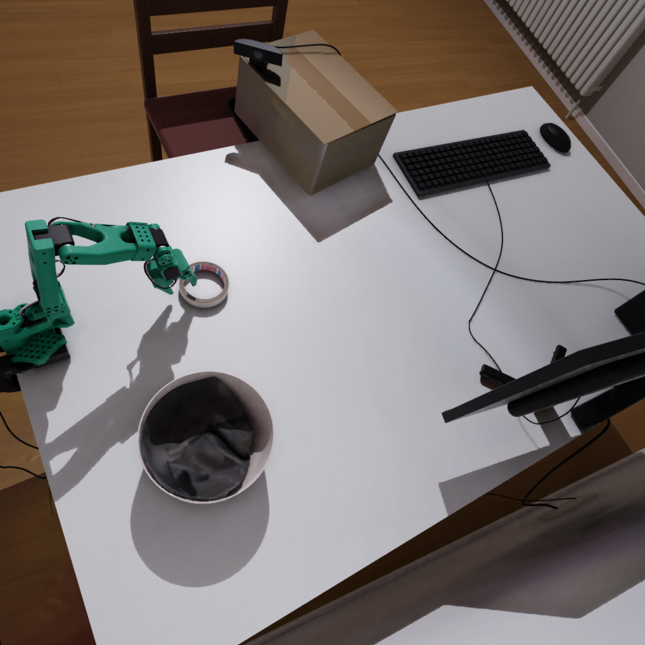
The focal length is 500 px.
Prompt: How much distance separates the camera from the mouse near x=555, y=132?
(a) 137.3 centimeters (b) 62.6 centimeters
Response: a

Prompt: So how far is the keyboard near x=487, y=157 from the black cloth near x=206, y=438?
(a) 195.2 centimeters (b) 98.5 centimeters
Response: b

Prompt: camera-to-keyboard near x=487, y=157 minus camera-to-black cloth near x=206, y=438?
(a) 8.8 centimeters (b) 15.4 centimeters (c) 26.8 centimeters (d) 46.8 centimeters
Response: d

